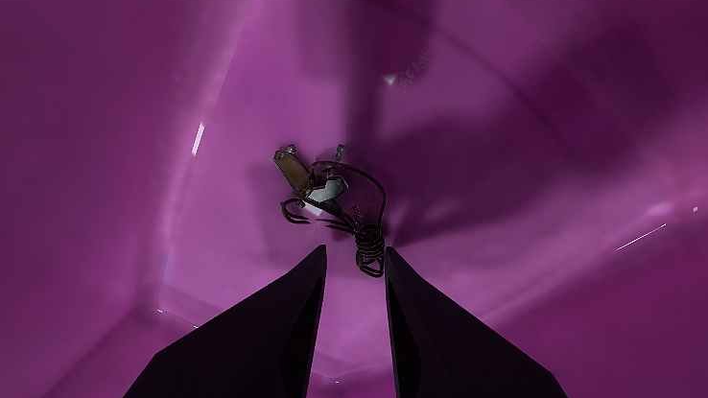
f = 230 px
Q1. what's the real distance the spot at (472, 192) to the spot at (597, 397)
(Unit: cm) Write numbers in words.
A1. Ten centimetres.

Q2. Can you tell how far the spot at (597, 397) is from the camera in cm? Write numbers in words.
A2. Ten centimetres.

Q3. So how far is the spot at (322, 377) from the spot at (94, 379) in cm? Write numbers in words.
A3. Seventeen centimetres.

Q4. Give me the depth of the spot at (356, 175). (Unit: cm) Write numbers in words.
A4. Ten centimetres.

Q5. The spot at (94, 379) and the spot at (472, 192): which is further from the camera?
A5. The spot at (94, 379).

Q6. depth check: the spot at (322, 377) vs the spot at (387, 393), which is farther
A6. The spot at (322, 377).

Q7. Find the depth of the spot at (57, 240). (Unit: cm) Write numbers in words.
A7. Eight centimetres.

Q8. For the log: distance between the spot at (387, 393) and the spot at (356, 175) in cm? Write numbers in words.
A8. Nineteen centimetres.

